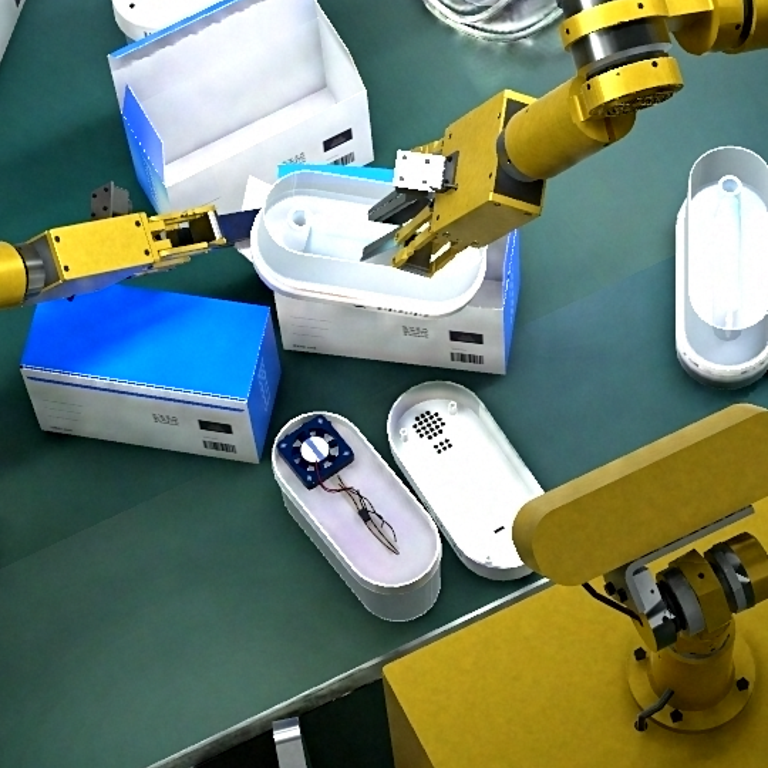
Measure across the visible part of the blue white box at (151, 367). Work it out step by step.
Real span: about 21.0 cm
Opposite edges: (25, 348), (277, 387)
Apparent span = sqrt((277 - 25)^2 + (387 - 348)^2) = 255 px
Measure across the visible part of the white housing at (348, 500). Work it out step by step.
Real span: about 18.4 cm
Opposite edges: (287, 424), (432, 604)
Apparent span = sqrt((432 - 287)^2 + (604 - 424)^2) = 231 px
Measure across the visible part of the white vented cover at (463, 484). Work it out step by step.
Real span: about 8.5 cm
Opposite edges: (427, 509), (515, 450)
Apparent span = sqrt((515 - 427)^2 + (509 - 450)^2) = 106 px
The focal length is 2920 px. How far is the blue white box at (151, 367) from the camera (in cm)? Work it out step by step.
Distance = focal length * real span / apparent span = 2920 * 21.0 / 255 = 240.5 cm
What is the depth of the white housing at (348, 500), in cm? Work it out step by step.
Distance = focal length * real span / apparent span = 2920 * 18.4 / 231 = 232.6 cm
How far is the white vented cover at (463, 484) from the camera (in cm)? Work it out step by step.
Distance = focal length * real span / apparent span = 2920 * 8.5 / 106 = 234.2 cm
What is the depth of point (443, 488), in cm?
236.0
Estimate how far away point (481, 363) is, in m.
2.394
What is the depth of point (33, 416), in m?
2.431
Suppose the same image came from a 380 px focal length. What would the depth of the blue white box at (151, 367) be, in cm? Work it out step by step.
Distance = focal length * real span / apparent span = 380 * 21.0 / 255 = 31.3 cm
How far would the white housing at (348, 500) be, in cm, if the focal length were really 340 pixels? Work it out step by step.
Distance = focal length * real span / apparent span = 340 * 18.4 / 231 = 27.1 cm
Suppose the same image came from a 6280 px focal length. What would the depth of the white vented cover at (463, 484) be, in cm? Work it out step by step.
Distance = focal length * real span / apparent span = 6280 * 8.5 / 106 = 503.6 cm
